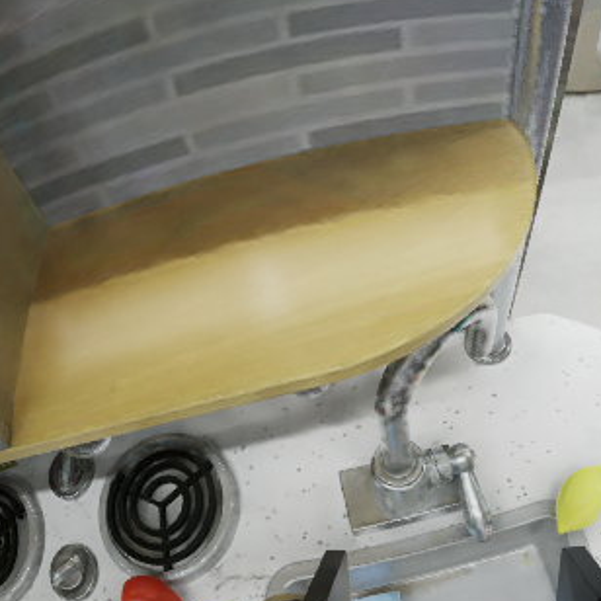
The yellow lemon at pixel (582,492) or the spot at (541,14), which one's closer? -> spot at (541,14)
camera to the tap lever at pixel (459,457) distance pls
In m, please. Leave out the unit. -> 0.347
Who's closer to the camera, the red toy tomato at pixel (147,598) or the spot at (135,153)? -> spot at (135,153)
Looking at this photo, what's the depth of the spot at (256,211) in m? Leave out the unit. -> 0.250
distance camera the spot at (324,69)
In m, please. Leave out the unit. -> 0.239
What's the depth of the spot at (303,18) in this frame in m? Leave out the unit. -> 0.217
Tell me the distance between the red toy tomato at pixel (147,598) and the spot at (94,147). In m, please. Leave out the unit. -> 0.306
